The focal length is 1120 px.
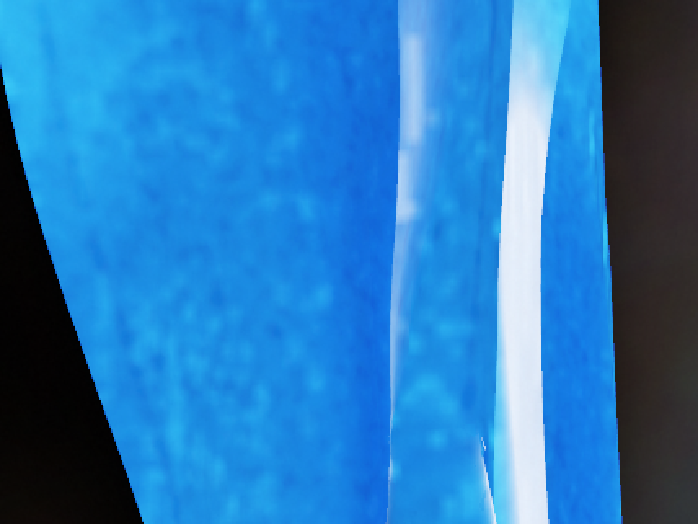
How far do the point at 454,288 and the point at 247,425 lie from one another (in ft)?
0.119

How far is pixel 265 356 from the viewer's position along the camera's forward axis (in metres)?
0.128

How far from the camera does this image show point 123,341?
120 millimetres

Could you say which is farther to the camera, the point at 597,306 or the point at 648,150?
the point at 648,150

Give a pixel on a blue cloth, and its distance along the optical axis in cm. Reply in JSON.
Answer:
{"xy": [207, 44], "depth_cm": 12.4}

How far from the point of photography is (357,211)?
136mm

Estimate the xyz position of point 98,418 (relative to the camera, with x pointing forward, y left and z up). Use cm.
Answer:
(12.0, 2.5, -1.6)

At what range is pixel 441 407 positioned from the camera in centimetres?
9.9

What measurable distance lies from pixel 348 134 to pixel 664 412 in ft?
0.253

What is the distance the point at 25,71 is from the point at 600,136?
83mm

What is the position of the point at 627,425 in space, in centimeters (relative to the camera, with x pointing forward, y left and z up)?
(17.3, -4.3, -2.5)

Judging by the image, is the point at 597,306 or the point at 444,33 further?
the point at 597,306

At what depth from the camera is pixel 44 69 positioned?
0.375 feet

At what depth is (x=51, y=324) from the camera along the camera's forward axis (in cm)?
11.7

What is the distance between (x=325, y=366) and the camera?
0.133 metres

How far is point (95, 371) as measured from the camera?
11.9 cm

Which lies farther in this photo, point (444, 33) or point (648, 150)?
point (648, 150)

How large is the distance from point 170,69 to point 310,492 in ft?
0.164
